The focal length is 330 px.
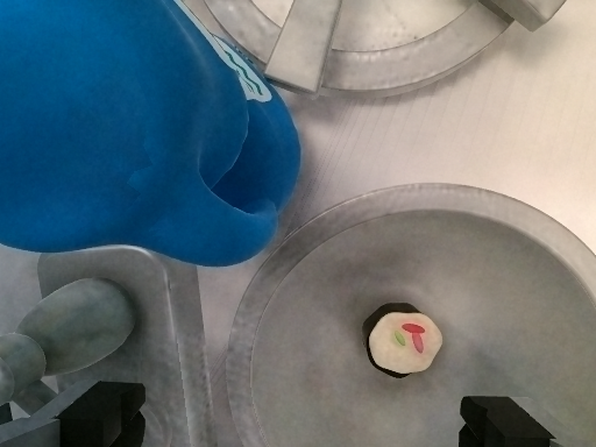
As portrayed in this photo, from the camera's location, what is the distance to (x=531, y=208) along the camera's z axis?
12.2 centimetres

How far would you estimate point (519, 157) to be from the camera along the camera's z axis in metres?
0.122

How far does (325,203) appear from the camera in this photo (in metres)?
0.130

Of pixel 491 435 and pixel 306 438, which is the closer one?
pixel 491 435

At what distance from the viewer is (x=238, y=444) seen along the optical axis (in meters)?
0.147

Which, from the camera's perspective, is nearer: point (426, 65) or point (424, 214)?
point (426, 65)

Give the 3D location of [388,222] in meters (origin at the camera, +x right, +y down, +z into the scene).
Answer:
(0.041, 0.000, 0.152)

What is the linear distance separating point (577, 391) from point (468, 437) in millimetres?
103

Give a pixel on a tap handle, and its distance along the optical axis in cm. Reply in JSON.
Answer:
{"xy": [78, 307], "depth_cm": 10.4}

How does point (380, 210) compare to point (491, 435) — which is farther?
point (380, 210)

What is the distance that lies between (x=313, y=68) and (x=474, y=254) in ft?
0.391

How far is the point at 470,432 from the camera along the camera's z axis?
0.258ft

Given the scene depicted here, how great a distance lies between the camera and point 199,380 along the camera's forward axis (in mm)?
138

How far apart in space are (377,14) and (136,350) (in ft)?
0.500

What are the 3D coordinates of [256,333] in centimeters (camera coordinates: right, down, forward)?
(-1.7, 4.5, 13.8)

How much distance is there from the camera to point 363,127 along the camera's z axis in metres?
0.125

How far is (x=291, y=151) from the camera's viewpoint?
9.9cm

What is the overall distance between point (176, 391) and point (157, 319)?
30mm
